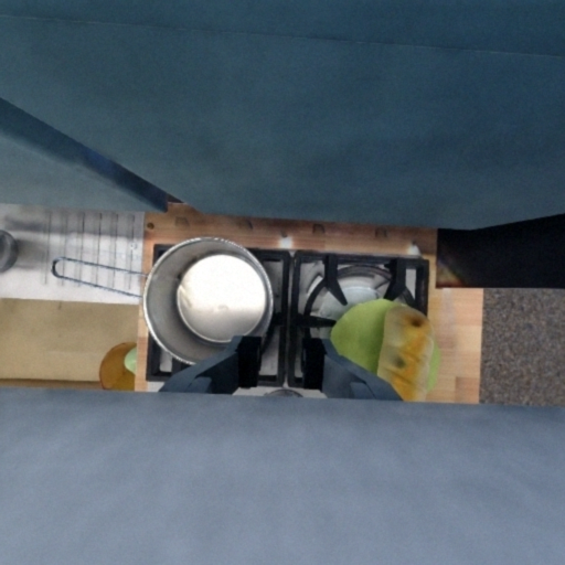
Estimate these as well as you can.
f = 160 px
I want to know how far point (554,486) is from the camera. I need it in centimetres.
2.4
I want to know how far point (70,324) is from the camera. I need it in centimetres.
27.4
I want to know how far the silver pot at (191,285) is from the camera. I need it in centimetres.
15.0
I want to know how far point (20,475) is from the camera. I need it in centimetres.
2.4
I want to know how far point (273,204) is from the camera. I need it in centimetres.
10.7
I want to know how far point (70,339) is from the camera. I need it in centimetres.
27.3
